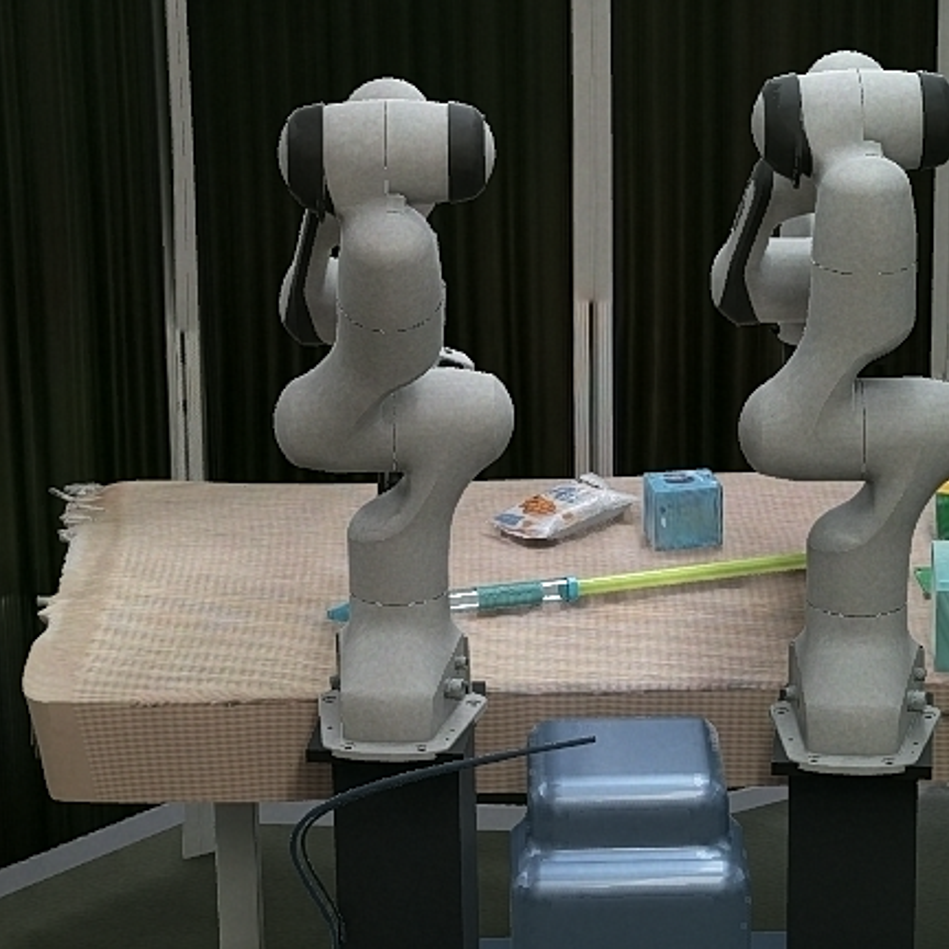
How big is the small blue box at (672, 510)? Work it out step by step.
Actual size ~ 9.9 cm
Opposite edges: (643, 510), (722, 510)
Size in pixels = 722 - 643 = 79 px
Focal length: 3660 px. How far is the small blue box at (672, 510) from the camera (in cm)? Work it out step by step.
Distance from the camera = focal length * actual size / size in pixels = 3660 * 9.9 / 79 = 458.7 cm
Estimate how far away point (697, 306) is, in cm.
517.2
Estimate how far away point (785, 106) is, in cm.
380.7
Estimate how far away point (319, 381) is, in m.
3.88
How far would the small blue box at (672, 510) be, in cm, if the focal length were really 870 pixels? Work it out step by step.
Distance from the camera = focal length * actual size / size in pixels = 870 * 9.9 / 79 = 109.0 cm
